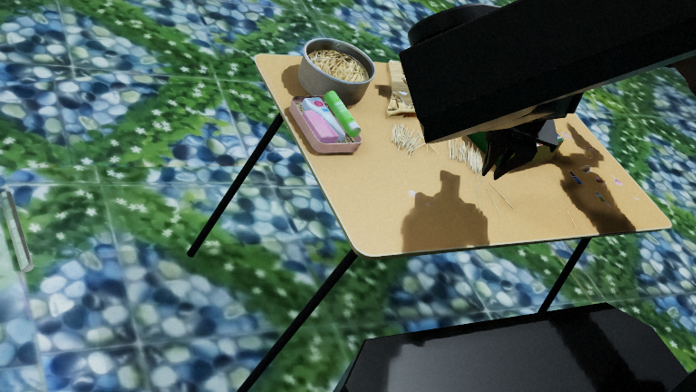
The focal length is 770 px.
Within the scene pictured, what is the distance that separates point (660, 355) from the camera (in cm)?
123.8

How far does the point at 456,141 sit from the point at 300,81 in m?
0.26

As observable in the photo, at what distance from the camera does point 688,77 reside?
1134 millimetres

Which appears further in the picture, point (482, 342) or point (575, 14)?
point (482, 342)

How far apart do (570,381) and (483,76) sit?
2.081 feet

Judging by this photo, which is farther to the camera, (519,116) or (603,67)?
(519,116)

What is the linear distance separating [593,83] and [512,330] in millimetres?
613

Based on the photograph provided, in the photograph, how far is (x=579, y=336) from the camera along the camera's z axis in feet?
3.94

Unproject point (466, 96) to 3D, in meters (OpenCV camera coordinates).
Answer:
(0.102, -0.085, 0.660)

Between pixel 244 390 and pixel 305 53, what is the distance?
1.722ft

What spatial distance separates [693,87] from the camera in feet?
3.70

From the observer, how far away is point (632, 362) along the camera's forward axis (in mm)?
1200

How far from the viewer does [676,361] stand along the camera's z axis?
48.88 inches

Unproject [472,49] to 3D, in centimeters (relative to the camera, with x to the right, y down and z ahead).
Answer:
(10.6, -12.4, 65.1)

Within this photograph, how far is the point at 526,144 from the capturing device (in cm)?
101.1

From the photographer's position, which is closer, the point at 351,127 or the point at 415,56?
the point at 415,56

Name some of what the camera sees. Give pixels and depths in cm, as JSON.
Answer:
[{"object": "green glue stick", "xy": [338, 106], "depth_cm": 110.0}, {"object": "white glue bottle", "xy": [317, 102], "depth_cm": 110.6}, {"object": "pink block", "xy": [314, 124], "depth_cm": 106.4}, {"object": "pink tray", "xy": [354, 145], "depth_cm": 107.6}]

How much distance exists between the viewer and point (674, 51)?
1.896 ft
